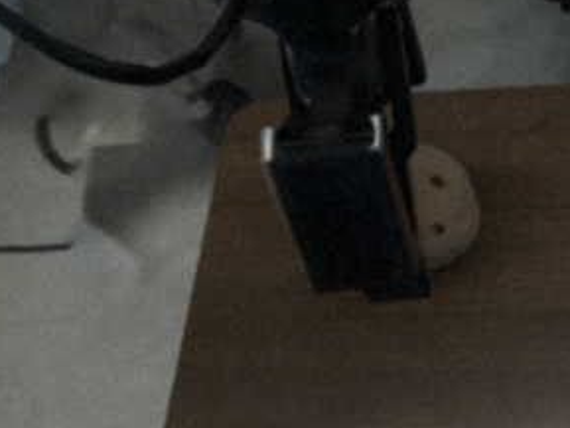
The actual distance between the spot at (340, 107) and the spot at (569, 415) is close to 16 centimeters.
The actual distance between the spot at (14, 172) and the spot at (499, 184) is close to 115 centimeters.
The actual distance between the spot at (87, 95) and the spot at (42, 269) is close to 25 centimeters.
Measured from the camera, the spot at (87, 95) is 163 centimeters away.
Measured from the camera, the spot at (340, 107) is 35 centimeters away.
